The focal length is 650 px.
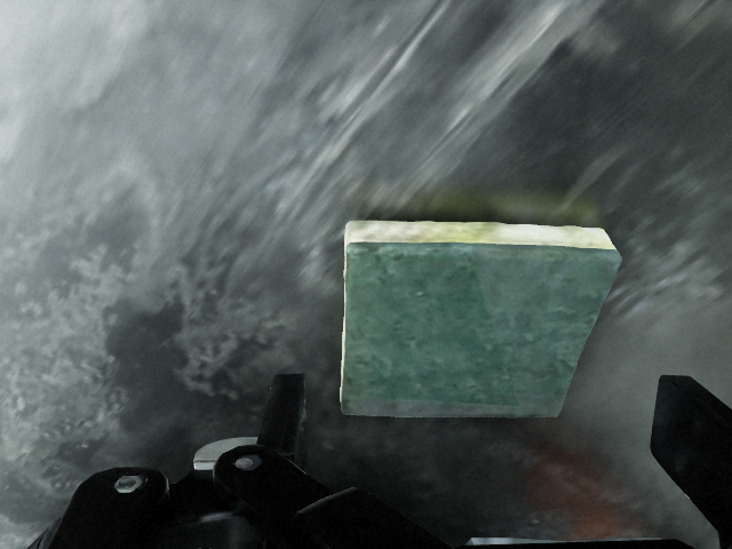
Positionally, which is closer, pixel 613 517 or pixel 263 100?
pixel 263 100

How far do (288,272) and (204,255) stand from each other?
27mm

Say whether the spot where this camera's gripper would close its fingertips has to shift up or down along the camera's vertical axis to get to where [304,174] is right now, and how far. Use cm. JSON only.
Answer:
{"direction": "up", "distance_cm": 5.8}

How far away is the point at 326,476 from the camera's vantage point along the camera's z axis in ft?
0.902

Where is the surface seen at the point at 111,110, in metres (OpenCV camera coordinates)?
(-0.067, -0.043, 0.170)

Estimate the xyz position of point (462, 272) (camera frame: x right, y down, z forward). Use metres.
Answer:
(0.027, 0.000, 0.182)

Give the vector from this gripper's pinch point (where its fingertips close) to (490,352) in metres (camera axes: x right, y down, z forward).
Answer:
(0.011, -0.005, 0.032)

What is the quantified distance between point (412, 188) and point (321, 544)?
4.66 inches

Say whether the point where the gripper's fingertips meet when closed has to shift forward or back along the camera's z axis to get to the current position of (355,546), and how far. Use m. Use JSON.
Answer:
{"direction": "back", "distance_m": 0.088}

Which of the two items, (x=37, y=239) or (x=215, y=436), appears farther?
(x=215, y=436)

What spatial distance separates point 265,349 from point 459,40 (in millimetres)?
122

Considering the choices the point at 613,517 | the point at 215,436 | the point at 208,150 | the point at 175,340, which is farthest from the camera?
the point at 613,517

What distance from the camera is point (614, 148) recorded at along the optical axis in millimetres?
179

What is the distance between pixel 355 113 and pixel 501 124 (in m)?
0.039

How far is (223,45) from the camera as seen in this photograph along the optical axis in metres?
0.160

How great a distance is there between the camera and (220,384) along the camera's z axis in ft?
0.781

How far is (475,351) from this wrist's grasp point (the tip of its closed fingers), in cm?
3.2

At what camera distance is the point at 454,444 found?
26.2 centimetres

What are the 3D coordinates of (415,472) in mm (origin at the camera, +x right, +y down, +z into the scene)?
(21, 84, 274)

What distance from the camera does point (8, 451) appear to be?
0.858ft

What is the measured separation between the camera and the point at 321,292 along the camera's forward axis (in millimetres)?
210

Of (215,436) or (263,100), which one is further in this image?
(215,436)

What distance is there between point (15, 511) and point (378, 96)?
251 millimetres

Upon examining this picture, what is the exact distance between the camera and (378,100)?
0.555 feet

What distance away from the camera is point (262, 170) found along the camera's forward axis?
0.597 ft

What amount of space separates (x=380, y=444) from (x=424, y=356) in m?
0.074

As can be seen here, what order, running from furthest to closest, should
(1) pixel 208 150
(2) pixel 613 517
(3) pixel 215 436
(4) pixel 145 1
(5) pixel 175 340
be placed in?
(2) pixel 613 517 → (3) pixel 215 436 → (5) pixel 175 340 → (1) pixel 208 150 → (4) pixel 145 1
